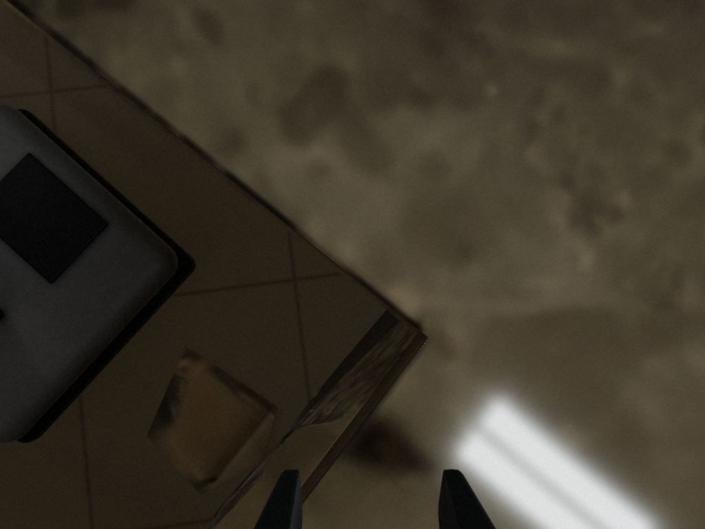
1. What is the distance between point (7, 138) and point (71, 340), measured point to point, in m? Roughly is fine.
0.39 metres
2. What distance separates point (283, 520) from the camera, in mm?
94 millimetres
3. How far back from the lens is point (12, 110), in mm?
1070 millimetres
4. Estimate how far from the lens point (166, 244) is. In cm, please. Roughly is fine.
107 centimetres
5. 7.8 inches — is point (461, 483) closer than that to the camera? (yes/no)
yes
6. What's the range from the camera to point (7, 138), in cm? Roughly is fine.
104 centimetres
